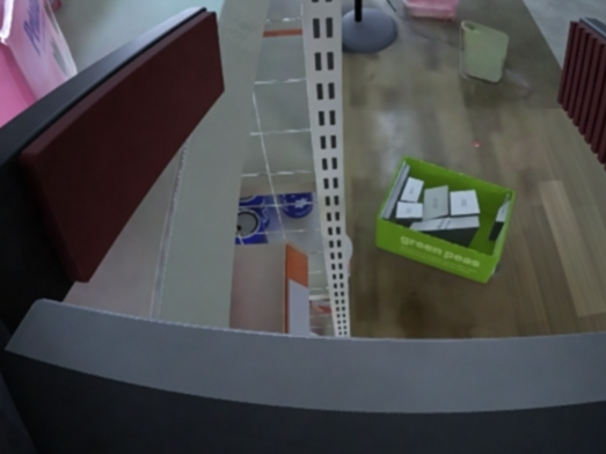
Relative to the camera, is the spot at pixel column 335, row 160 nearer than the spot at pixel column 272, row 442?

No.

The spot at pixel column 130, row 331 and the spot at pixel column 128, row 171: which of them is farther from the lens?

spot at pixel column 128, row 171

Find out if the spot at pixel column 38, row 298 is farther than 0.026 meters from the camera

Yes.

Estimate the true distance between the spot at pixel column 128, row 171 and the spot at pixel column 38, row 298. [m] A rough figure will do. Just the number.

0.03

